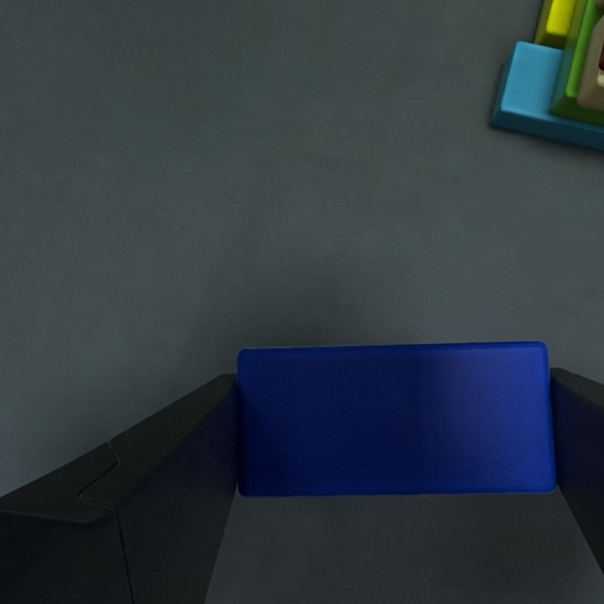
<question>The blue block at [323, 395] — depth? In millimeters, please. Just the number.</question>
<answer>99</answer>
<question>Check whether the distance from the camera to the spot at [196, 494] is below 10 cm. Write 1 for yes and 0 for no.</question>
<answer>1</answer>
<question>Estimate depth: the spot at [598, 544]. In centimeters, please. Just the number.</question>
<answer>8.5</answer>
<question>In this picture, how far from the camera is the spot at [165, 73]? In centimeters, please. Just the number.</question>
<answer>21.6</answer>
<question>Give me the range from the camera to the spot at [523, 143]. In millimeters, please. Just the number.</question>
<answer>204</answer>
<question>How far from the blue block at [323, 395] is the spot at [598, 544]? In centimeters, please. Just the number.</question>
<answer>4.8</answer>
